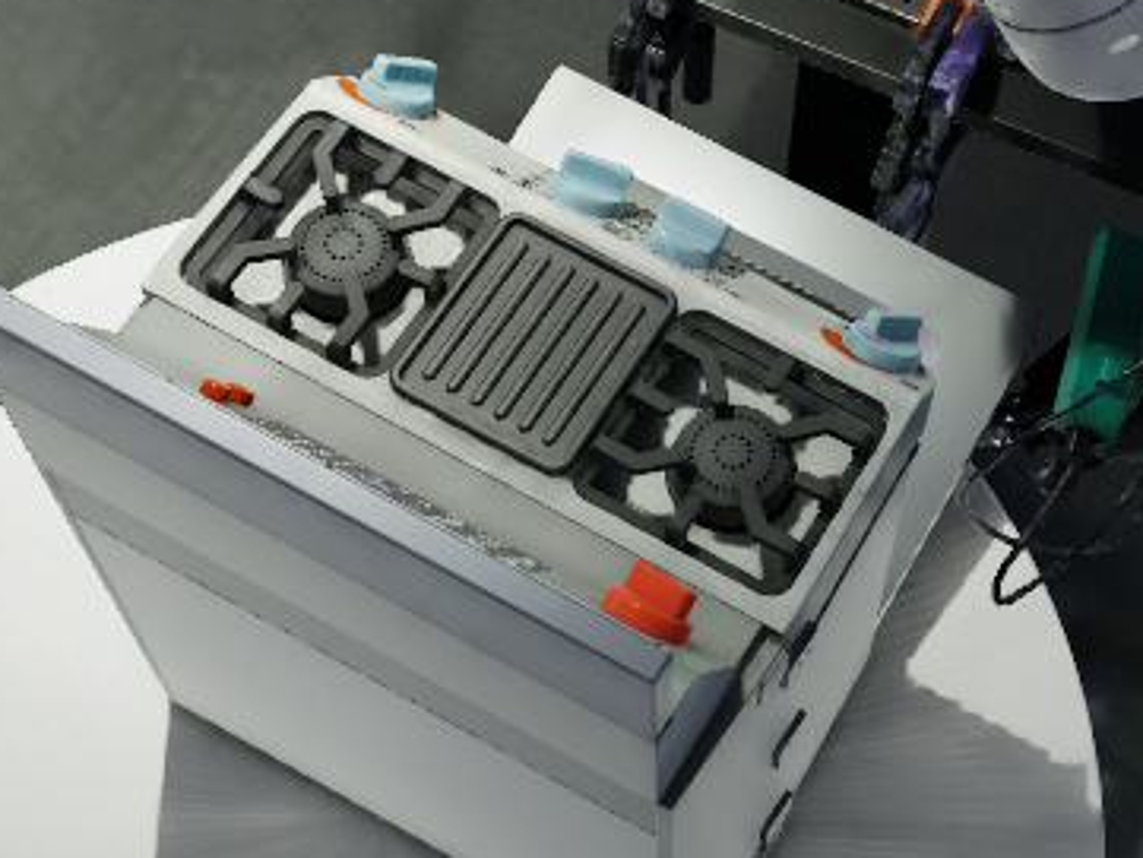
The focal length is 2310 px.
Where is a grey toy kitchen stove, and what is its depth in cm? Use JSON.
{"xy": [438, 571], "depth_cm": 95.4}
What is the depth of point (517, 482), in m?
1.135
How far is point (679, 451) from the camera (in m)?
1.142
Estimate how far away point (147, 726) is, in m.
1.444
